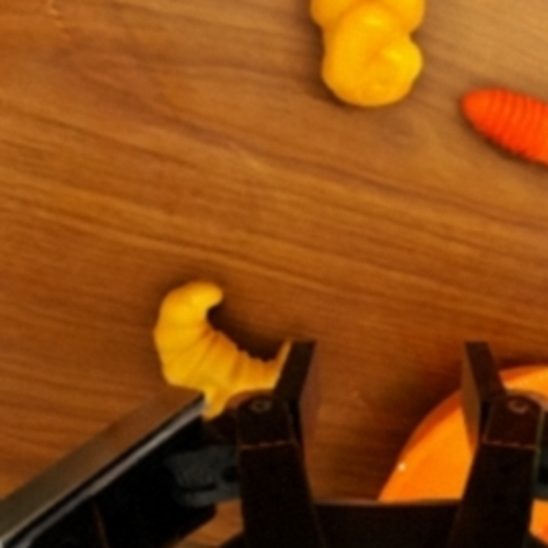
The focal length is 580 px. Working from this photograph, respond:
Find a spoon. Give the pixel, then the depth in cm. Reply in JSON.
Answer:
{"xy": [493, 117], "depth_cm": 20.6}

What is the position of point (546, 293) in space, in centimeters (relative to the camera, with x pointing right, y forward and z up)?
(12.3, 24.2, -0.9)

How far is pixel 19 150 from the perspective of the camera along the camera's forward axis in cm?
21.6

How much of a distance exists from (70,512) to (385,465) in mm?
203

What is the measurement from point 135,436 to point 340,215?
0.141 metres

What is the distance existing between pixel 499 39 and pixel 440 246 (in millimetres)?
89

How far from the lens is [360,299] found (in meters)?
0.240

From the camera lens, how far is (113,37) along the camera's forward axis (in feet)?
0.669

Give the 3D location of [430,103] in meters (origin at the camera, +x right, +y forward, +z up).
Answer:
(0.059, 0.215, 0.067)

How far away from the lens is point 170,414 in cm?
11.9

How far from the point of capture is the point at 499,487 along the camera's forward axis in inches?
3.31

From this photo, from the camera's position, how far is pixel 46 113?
0.212 meters

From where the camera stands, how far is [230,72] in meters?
0.210

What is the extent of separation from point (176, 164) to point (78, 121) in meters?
0.043

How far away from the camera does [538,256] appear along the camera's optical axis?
0.775 feet
